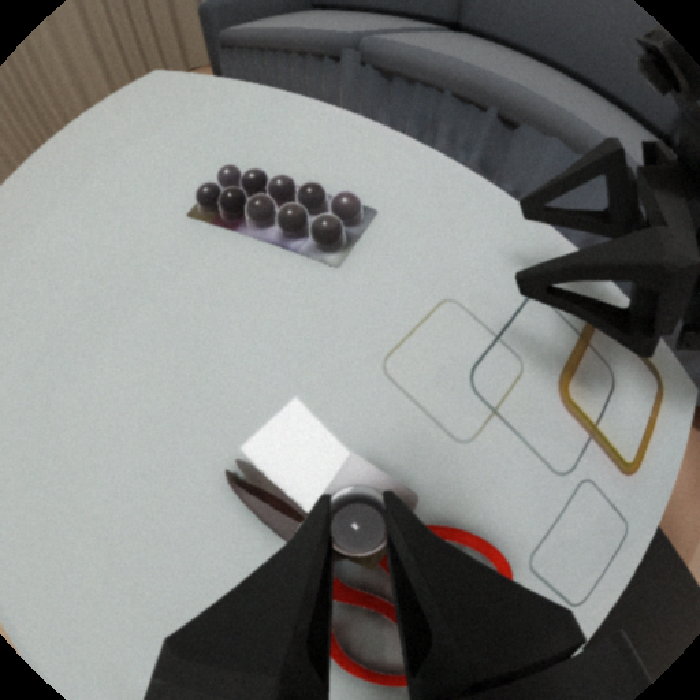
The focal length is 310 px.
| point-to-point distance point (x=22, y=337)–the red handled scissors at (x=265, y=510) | 12.0 inches |
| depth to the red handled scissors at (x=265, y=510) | 5.5 inches |
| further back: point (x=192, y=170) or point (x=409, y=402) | Point (x=192, y=170) |
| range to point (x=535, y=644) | 0.9 inches |
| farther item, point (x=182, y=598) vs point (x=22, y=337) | Point (x=22, y=337) |
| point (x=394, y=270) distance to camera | 8.0 inches |
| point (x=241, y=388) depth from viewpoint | 6.8 inches |
